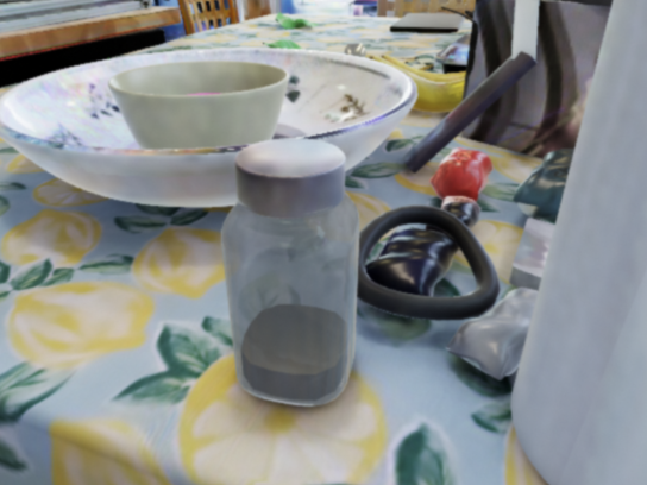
How far does the black band at column 462, row 232 sit from pixel column 33, row 385?
a: 4.9 cm
b: 23.3 cm
c: 10.7 cm
d: 2.3 cm
b
Which is more close to camera, pixel column 126, row 83 or the black band at column 462, row 232?
a: the black band at column 462, row 232
b: pixel column 126, row 83
a
Find the distance between pixel column 5, row 417 and the camera.
a: 22.2 cm
b: 43.4 cm
a
does the small glass jar at column 289, row 281 exceed 37 cm in distance from the camera
a: Yes
b: No
b
is the camera less than 400 cm away from the chair at column 236, row 8
a: Yes
b: No
a
Report the point-to-point distance between the small glass jar at column 289, row 281 and pixel column 126, row 83.
a: 58.2 cm
b: 32.3 cm
b
Please verify whether the lens is less than 15 cm from pixel column 201, row 157.
a: No
b: Yes
a
depth of pixel column 33, row 385
a: 12.7 cm
b: 40.8 cm
c: 22.8 cm
c
